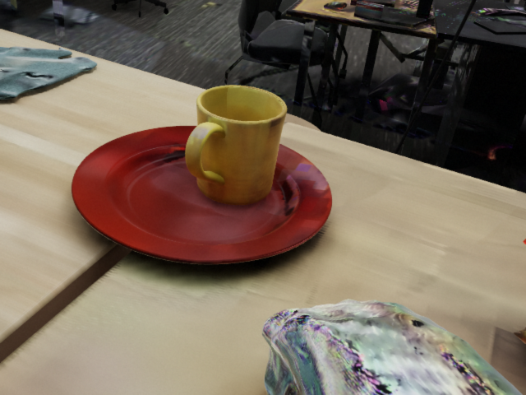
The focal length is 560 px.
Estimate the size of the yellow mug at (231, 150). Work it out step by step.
Actual size ≈ 12.8 cm
Edges: (221, 203), (245, 85)
Size in pixels = √((245 - 221)² + (203 - 85)²) = 120 px
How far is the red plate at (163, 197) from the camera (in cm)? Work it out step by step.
Actual size ≈ 25.4 cm
Edges: (75, 170), (324, 223)
Size in pixels = √((324 - 75)² + (223 - 170)²) = 255 px
Distance from the camera = focal length × actual size / size in pixels = 560 × 25.4 / 255 = 55.8 cm
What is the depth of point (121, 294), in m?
0.460
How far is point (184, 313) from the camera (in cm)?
45.0
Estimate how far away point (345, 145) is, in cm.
74.3
